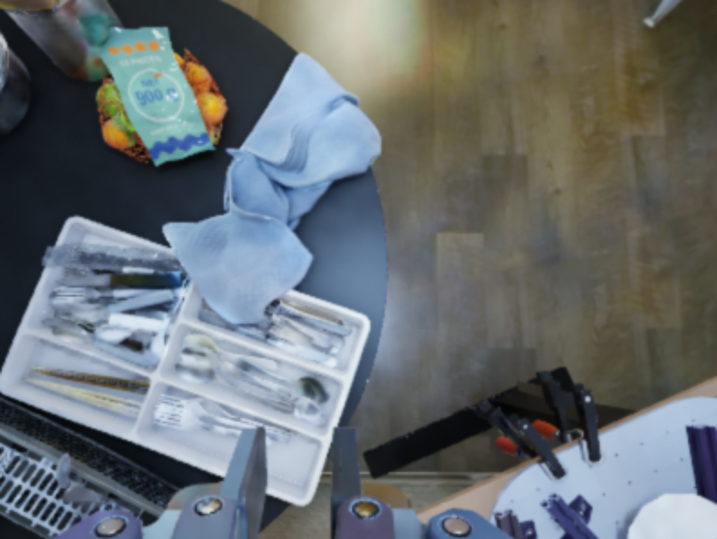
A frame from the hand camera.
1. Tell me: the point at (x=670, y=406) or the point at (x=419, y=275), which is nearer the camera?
The point at (x=670, y=406)
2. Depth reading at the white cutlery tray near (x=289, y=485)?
Approximately 68.4 cm
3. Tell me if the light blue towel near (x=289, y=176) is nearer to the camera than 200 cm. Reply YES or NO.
YES
